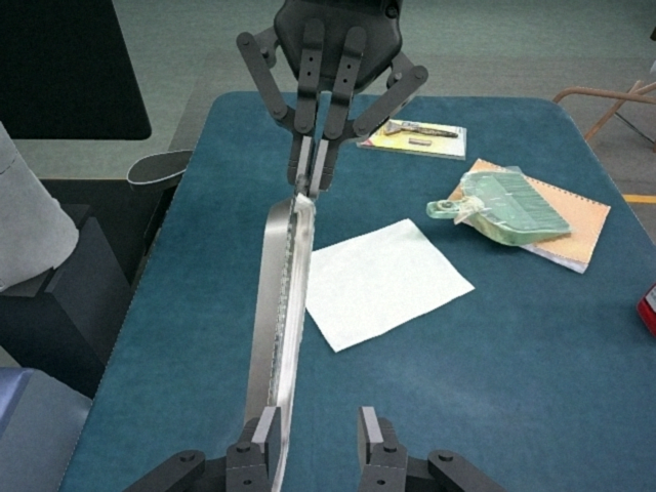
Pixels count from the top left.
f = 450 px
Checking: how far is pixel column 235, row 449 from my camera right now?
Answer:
158 mm
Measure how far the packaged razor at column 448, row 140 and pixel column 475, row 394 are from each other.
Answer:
476 mm
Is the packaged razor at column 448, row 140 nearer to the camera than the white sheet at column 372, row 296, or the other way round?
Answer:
the white sheet
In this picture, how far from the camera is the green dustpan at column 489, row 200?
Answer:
629 mm
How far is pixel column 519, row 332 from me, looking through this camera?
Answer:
532 mm
